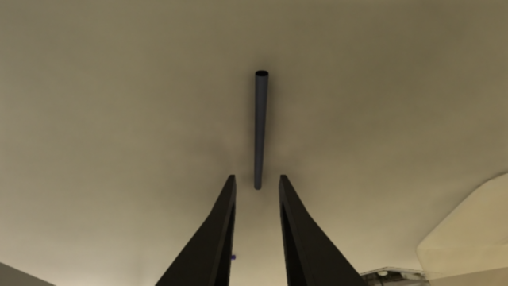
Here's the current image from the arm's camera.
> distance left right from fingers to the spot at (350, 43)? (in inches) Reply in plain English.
The left-right offset of the spot at (350, 43) with respect to the end effector is 1.3 inches to the right.
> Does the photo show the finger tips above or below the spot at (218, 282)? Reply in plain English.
The finger tips appear above the spot at (218, 282) in the photo.
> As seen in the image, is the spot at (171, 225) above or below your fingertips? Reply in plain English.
The spot at (171, 225) appears below the fingertips in the image.
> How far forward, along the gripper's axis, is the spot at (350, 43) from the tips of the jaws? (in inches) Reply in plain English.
Counting only the direction the gripper points, the spot at (350, 43) is ahead of the jaw tips by 0.3 inches.
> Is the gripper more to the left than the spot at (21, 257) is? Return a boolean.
false
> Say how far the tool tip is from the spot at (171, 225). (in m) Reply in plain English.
From the fingertips, the distance to the spot at (171, 225) comes to 0.128 meters.
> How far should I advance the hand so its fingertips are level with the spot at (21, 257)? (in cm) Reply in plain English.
In the pointing direction, the distance still to close between the jaws and the spot at (21, 257) is 1.1 centimeters.
